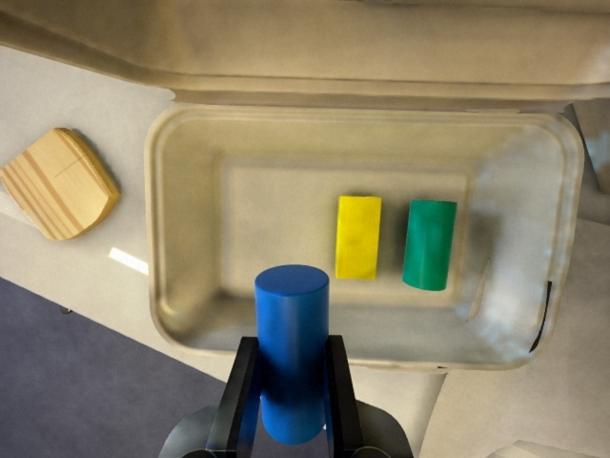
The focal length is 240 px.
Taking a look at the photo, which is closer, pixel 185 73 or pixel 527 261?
pixel 185 73

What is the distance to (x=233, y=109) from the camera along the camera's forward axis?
0.14m

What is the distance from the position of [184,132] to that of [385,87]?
0.378ft

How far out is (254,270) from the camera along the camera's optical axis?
18.5 centimetres

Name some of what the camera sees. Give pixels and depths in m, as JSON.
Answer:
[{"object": "yellow slab", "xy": [365, 211], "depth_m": 0.164}, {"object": "light wooden block", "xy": [71, 201], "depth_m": 0.176}, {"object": "blue cylinder", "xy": [306, 320], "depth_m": 0.080}, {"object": "green toy block", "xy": [435, 247], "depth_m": 0.151}]

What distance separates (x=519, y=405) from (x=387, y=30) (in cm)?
27.7

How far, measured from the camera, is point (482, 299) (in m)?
0.17

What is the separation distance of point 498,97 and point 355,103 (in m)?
0.07

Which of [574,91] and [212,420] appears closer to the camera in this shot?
[212,420]

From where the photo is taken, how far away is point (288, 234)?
7.13 inches

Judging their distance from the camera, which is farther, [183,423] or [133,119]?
[133,119]

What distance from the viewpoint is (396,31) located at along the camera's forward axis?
0.10 meters

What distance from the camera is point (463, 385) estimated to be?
18.5 centimetres

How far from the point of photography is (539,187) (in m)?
0.14

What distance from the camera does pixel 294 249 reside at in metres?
0.18

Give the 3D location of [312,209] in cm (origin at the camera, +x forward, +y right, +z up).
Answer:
(17.8, 0.5, 1.4)

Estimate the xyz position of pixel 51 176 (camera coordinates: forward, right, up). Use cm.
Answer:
(17.4, -18.0, 3.7)

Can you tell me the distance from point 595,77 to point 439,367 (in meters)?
0.16
